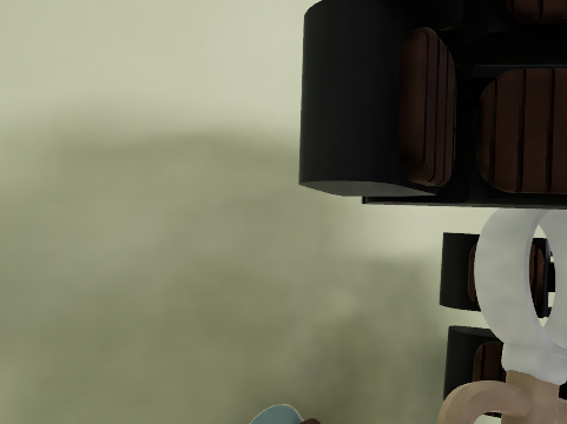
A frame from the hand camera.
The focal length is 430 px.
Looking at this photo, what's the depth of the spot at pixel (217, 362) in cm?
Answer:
The camera is 12.0 cm from the spot at pixel (217, 362).
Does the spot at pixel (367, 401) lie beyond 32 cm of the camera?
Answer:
No.
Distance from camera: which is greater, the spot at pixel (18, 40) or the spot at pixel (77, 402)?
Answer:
Looks like the spot at pixel (18, 40).
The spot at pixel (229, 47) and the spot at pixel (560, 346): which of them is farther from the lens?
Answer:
I'd go with the spot at pixel (229, 47).
